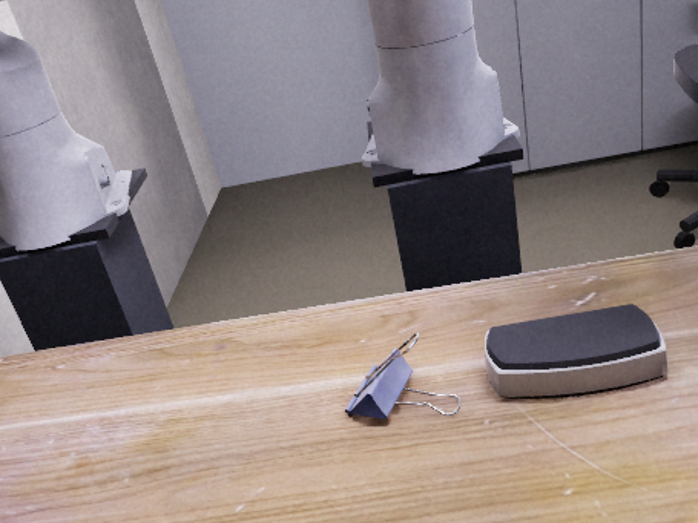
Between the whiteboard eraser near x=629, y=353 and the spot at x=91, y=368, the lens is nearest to the whiteboard eraser near x=629, y=353.
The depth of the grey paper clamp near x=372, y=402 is fifty-one centimetres.
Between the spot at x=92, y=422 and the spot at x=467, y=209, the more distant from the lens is the spot at x=467, y=209.
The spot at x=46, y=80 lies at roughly eighty-five centimetres from the camera.
